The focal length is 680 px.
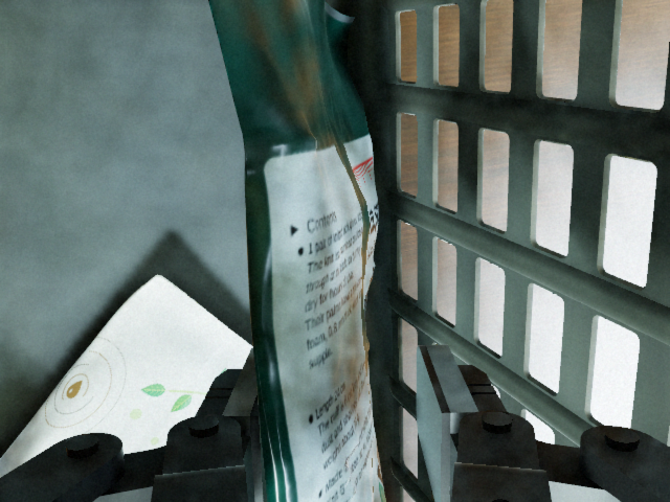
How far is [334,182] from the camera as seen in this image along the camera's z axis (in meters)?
0.139

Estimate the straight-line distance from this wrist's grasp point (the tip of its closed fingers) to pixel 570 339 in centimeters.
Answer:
5.4

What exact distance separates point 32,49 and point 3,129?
0.083 ft

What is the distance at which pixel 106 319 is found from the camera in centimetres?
23.0

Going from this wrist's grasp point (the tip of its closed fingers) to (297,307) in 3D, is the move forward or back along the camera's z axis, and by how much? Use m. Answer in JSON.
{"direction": "back", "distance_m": 0.032}

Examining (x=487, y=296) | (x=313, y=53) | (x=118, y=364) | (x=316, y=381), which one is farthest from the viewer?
(x=487, y=296)

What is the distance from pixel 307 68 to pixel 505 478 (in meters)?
0.087

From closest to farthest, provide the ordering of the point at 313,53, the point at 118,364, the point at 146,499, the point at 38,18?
the point at 146,499, the point at 313,53, the point at 38,18, the point at 118,364

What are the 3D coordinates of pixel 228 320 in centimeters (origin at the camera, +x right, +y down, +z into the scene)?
(-3.8, 2.5, 24.4)

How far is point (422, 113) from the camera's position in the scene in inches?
8.06

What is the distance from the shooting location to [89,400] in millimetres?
215

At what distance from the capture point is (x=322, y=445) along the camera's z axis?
5.03 inches

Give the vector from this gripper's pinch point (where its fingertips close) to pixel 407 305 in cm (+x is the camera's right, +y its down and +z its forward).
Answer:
(2.2, -1.4, 8.0)

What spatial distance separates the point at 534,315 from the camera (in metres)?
0.323

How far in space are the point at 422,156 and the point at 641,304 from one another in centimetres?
8.9

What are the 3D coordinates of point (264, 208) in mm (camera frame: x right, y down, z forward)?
(-12, -7, 111)

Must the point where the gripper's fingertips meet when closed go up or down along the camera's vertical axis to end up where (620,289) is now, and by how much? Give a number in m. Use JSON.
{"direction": "up", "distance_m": 0.025}

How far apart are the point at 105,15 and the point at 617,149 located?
150 millimetres

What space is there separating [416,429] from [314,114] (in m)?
0.221

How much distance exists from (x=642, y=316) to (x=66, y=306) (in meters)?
0.174

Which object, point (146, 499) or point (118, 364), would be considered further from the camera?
point (118, 364)

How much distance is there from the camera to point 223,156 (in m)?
0.226

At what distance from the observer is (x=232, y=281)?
0.788 ft

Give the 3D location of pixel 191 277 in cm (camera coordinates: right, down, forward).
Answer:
(-5.0, 0.9, 23.5)

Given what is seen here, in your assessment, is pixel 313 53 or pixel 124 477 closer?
pixel 124 477

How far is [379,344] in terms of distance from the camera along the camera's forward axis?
0.849 ft

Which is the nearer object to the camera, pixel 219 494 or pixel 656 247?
pixel 219 494
